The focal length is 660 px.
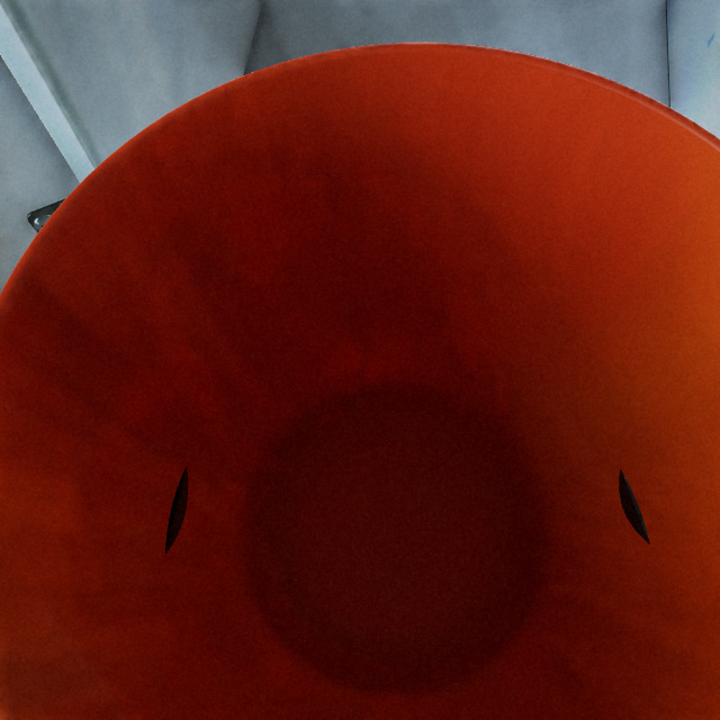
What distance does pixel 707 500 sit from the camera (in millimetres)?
77

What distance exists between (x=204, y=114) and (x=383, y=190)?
0.087 feet

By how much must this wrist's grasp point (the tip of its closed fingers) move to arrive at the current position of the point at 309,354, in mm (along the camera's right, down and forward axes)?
(-15, -15, 0)

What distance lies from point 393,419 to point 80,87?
0.140 meters

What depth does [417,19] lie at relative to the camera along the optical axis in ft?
1.268

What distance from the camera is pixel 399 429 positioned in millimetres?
137

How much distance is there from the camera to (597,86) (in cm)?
6.6

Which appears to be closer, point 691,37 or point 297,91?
point 297,91

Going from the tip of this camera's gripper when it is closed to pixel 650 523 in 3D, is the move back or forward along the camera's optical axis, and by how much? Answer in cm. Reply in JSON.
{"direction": "back", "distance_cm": 2.7}

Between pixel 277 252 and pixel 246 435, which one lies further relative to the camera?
pixel 246 435

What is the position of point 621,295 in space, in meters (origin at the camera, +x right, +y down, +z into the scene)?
(0.033, -0.008, 0.083)

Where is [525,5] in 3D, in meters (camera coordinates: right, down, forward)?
(0.098, -0.210, 0.392)

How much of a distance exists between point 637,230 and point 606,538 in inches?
1.89

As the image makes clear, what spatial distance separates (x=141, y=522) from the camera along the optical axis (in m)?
0.081

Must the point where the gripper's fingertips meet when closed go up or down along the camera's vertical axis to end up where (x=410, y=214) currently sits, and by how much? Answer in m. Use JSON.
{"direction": "up", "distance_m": 0.033}

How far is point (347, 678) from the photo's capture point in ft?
0.377

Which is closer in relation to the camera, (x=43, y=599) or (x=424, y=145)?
(x=43, y=599)

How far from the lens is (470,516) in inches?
5.13

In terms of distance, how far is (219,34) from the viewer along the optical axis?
31.9cm

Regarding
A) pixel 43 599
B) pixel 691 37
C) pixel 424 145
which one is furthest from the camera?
pixel 691 37

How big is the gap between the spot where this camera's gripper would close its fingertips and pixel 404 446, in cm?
2.1

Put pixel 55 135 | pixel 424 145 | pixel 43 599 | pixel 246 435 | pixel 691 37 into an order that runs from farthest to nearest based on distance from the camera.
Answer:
pixel 691 37
pixel 55 135
pixel 246 435
pixel 424 145
pixel 43 599

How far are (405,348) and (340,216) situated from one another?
0.127ft

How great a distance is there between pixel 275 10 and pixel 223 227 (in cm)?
36.2

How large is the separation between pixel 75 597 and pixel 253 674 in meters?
0.038

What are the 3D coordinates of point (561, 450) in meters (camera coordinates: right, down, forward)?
(0.034, 0.015, 0.113)

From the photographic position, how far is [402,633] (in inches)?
4.82
